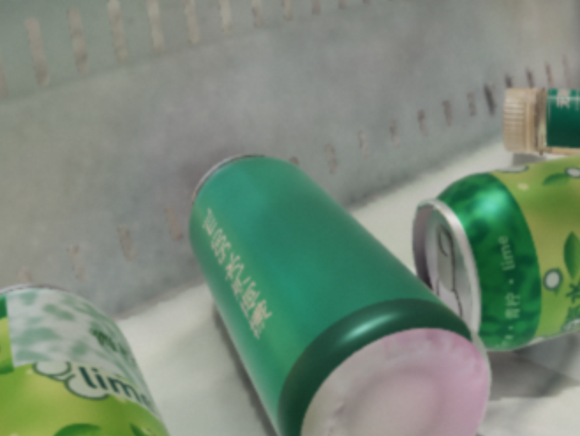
Can you tell how far point (x=367, y=392) is from the camera?

About 0.178 meters.

Can you tell how far the teal green drink can seen at (x=392, y=352) is from the camera?

About 0.167 meters.

Can you tell how far point (x=62, y=417) is from the camera?

About 0.146 meters.

Can you tell how far point (x=76, y=112) is from the camera?

About 0.293 meters.

Can you tell how far point (x=4, y=228) is from the camera?

About 0.278 meters.

Can you tell how far point (x=342, y=420) is from the camera?

About 0.176 meters.

